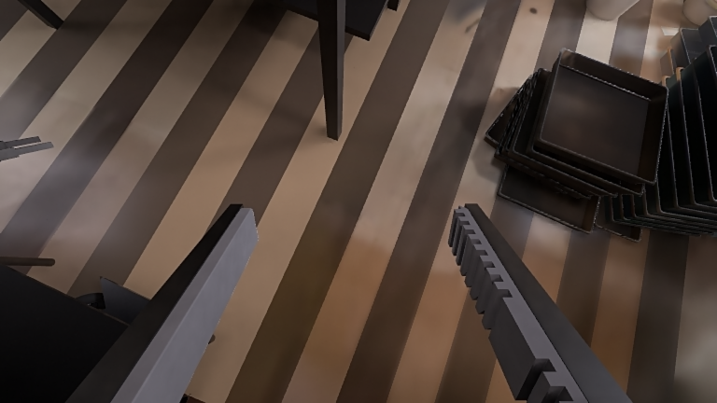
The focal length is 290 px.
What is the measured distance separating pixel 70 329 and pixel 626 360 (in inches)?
58.06

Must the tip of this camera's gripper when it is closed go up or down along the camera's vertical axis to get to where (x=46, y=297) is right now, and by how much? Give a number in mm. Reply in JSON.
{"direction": "down", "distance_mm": 181}

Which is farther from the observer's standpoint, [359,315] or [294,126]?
[294,126]

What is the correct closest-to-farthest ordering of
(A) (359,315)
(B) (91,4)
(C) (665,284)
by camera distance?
(A) (359,315)
(C) (665,284)
(B) (91,4)

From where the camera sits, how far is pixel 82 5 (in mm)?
1101

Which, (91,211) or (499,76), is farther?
(499,76)

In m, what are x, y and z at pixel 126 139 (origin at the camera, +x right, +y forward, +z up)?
(-0.782, 0.992, 0.209)

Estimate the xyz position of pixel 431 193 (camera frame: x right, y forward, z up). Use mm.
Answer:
(254, 1020, 27)

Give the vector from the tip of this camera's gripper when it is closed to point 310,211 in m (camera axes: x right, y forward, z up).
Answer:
(-0.158, 0.889, -0.026)

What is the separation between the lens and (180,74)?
1.062m

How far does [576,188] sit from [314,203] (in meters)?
0.851

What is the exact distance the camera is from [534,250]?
3.272 ft

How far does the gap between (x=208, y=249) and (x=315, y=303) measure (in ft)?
2.958

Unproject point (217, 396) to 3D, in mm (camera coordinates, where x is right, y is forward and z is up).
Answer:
(-401, 834, -554)

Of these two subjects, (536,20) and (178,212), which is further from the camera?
(536,20)

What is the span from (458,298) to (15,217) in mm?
1406

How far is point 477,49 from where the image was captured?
1.176 m

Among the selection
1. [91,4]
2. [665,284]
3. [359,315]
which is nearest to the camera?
[359,315]

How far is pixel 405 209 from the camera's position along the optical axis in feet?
3.282

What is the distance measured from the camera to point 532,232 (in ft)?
3.319

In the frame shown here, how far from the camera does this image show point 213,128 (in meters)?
1.022

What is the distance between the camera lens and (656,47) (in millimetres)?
1242

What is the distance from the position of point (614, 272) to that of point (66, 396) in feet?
4.862

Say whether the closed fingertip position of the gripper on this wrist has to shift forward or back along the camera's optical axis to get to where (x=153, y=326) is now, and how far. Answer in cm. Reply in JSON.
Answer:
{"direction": "back", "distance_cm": 3.8}

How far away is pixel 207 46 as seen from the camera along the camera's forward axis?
1097mm

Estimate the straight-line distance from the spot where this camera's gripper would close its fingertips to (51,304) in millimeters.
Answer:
794

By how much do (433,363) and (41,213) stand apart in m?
1.299
